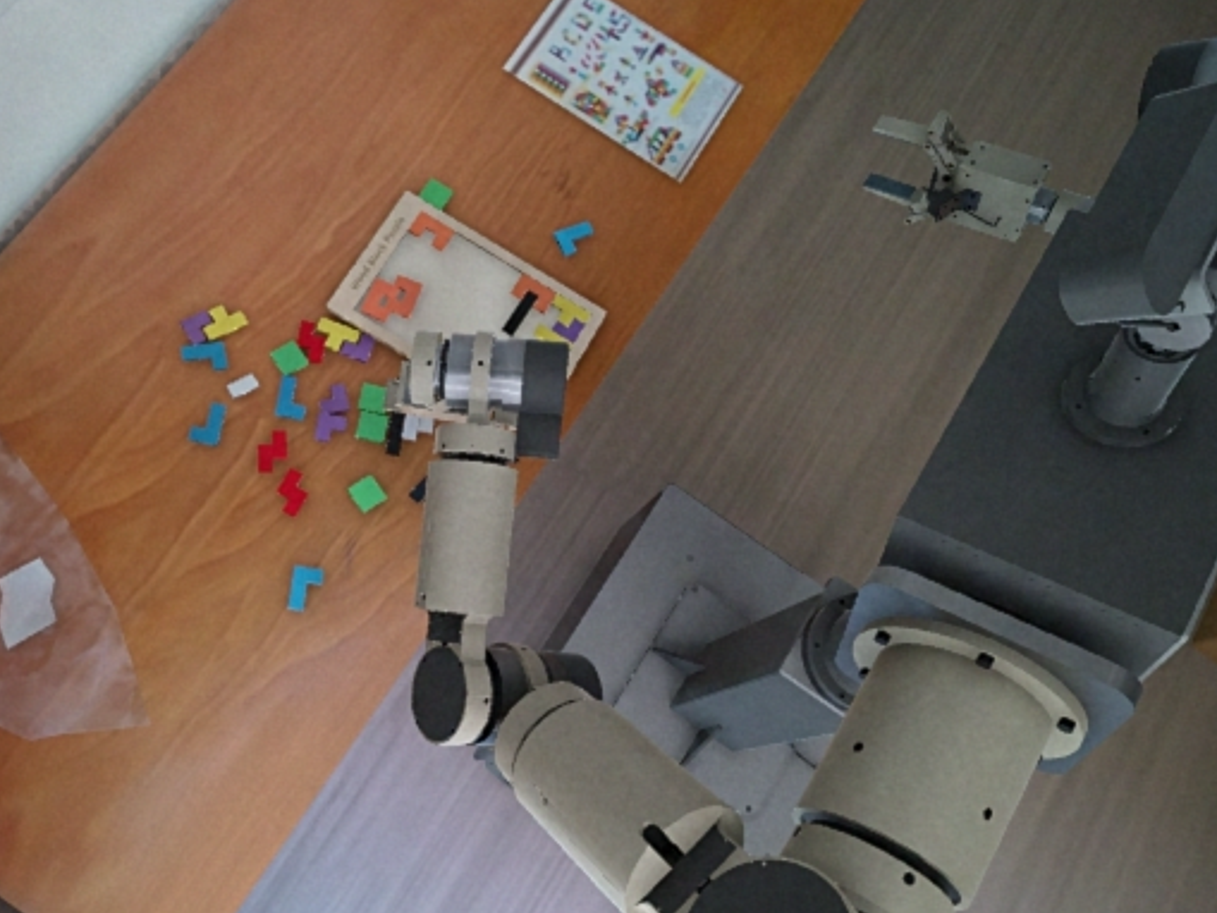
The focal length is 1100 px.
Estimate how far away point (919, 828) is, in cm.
66.9
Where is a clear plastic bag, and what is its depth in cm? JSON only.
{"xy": [3, 574], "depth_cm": 107.8}
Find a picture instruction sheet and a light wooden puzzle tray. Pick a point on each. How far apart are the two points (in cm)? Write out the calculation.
Picture instruction sheet: at (649, 99), depth ≈ 133.9 cm
Light wooden puzzle tray: at (476, 273), depth ≈ 124.4 cm
Difference in the image plane ≈ 31.7 cm
Depth difference = 133.9 − 124.4 = 9.5 cm
Distance = √(difference in the image plane² + depth difference²) = √(31.7² + 9.5²) = 33.1 cm
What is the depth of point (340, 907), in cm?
176.4
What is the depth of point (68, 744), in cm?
106.0
